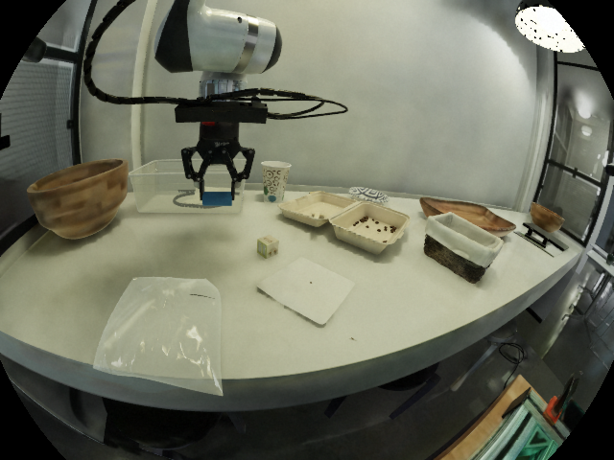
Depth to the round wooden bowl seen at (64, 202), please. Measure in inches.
I'd estimate 10.6 in.
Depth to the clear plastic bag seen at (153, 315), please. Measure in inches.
I'd estimate 8.5 in.
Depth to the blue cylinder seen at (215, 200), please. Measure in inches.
I'd estimate 16.4 in.
